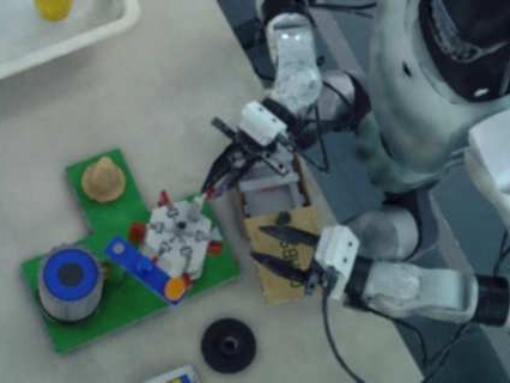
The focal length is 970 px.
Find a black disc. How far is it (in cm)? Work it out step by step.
Position in the image: (217, 352)
Edges: (228, 318), (228, 374)
Size in the image = 374 - 318 = 56 px
Actual size ≈ 7.2 cm
Distance from the camera = focal length · actual size / size in the image = 970 · 7.2 / 56 = 124.7 cm
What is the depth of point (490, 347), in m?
2.16
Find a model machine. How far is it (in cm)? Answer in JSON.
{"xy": [91, 272], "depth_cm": 112.6}
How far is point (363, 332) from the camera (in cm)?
130.1
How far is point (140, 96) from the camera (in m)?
1.34
